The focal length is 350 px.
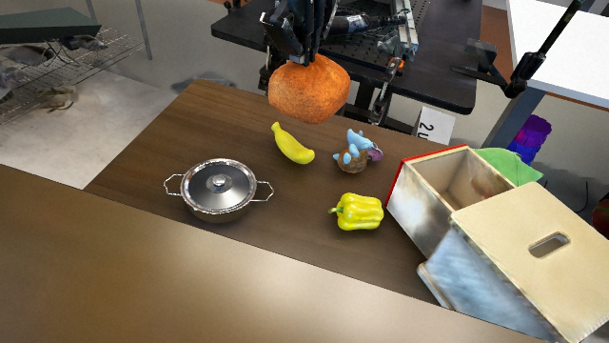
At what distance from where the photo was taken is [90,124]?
1599 millimetres

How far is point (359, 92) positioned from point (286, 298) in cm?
158.5

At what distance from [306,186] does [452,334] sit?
30.4 centimetres

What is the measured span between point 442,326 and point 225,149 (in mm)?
407

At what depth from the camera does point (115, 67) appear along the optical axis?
1.94 meters

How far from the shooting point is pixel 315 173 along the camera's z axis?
556 mm

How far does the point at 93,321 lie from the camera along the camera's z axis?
0.25 m

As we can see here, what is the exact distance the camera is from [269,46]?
74.3cm

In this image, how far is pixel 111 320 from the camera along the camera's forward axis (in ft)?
0.82

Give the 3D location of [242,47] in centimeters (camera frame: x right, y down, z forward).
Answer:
(-39.7, -79.0, 225.8)

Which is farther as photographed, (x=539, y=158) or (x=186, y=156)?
(x=539, y=158)

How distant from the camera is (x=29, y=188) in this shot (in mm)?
317

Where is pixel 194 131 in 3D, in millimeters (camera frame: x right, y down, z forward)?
(-183, -67, 591)

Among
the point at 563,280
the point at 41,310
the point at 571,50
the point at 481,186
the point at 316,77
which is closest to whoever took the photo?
the point at 41,310

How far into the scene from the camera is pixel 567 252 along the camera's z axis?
364 mm

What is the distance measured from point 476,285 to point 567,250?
0.321 ft

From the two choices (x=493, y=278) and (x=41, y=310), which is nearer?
(x=41, y=310)
